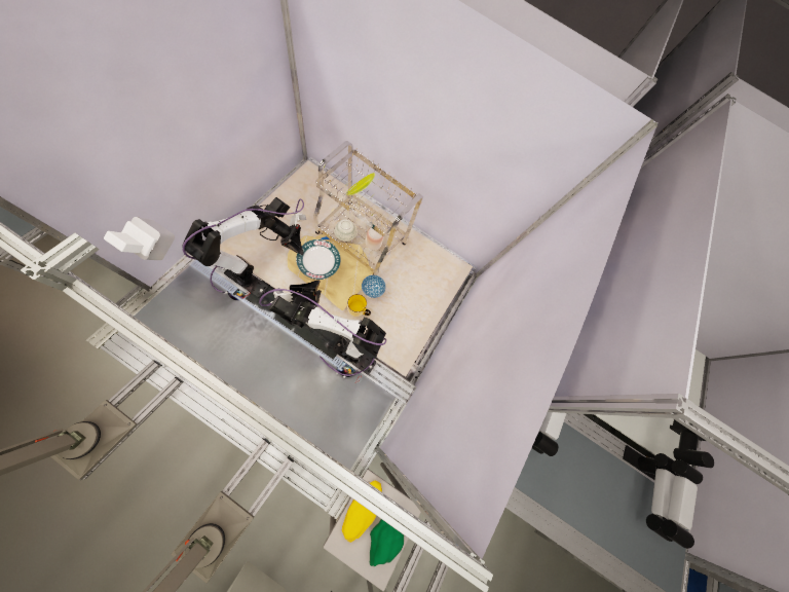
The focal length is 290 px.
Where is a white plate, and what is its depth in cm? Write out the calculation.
Location: (313, 264)
Endpoints: (295, 259), (340, 259)
Apparent size = 340 − 295 = 45 px
Actual size ≈ 19.6 cm
Depth = focal length × actual size / apparent size = 290 × 19.6 / 45 = 126.3 cm
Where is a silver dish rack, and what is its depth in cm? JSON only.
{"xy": [417, 198], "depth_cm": 115.9}
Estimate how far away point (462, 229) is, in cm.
145.7
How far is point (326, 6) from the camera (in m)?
0.987
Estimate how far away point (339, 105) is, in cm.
128.1
